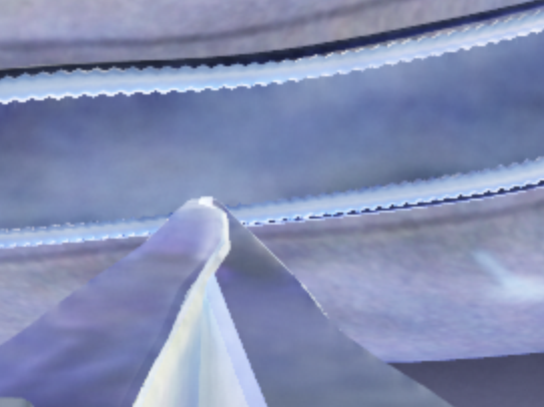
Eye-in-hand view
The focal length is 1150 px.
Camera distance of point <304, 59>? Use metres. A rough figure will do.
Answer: 0.13 metres
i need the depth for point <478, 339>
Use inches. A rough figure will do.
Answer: 7 inches
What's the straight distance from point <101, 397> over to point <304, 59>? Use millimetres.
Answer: 64 millimetres
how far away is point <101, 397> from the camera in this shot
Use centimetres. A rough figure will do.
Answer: 8 centimetres
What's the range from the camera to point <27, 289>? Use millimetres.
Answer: 169 millimetres
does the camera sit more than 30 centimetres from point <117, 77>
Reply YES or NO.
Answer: NO
